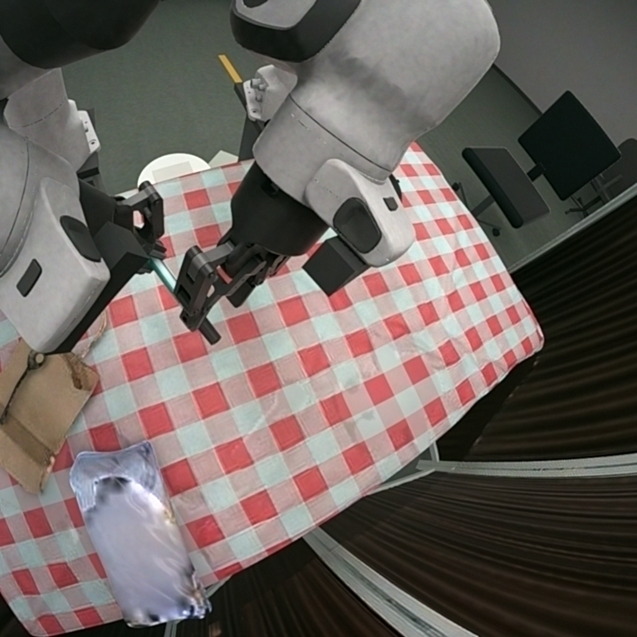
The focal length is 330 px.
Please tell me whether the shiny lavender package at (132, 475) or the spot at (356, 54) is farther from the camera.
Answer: The shiny lavender package at (132, 475)
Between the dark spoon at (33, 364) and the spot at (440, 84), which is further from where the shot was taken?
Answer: The dark spoon at (33, 364)
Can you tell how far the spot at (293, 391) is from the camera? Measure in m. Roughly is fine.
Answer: 0.46m
